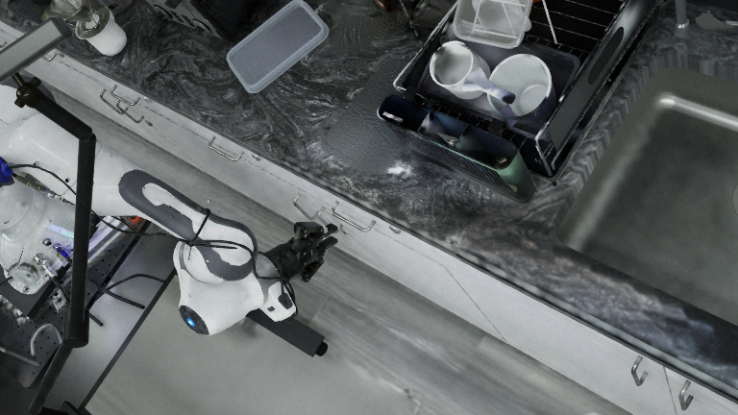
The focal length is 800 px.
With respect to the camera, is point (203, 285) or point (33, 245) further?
point (33, 245)

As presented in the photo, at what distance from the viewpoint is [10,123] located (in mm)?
1274

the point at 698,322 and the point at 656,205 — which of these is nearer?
the point at 698,322

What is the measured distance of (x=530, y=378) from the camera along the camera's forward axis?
2.106m

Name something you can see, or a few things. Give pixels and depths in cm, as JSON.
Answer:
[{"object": "cutlery caddy", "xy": [474, 165], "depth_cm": 127.6}, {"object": "pale lavender utensil", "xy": [478, 83], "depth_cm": 128.3}, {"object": "plastic container lid", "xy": [256, 53], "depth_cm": 175.8}]

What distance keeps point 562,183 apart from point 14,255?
45.71 inches

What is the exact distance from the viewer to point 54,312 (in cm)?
179.3

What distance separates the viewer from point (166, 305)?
8.760ft

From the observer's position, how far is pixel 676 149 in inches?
56.95

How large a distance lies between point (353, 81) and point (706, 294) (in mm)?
776

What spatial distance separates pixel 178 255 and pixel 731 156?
989 millimetres

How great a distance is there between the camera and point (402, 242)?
1649 millimetres

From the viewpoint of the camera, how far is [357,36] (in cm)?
166.7

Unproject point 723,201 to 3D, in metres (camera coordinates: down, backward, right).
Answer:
(-0.011, -1.378, 0.613)

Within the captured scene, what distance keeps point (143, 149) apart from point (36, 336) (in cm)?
135.5

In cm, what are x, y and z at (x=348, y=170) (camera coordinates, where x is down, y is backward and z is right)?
(-7.1, -152.8, -4.0)

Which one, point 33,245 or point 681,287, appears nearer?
point 681,287

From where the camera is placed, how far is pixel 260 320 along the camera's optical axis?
2.399 meters
